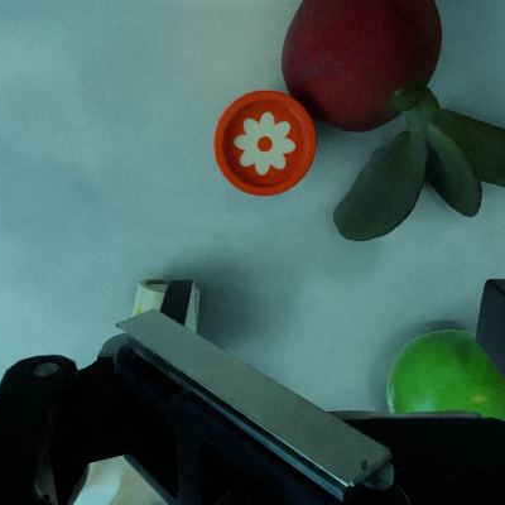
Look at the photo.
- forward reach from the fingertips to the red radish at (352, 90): 0.11 m
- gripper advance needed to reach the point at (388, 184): 0.13 m
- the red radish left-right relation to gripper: right
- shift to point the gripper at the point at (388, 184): right 0.05 m, up 0.00 m
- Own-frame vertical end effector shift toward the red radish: up
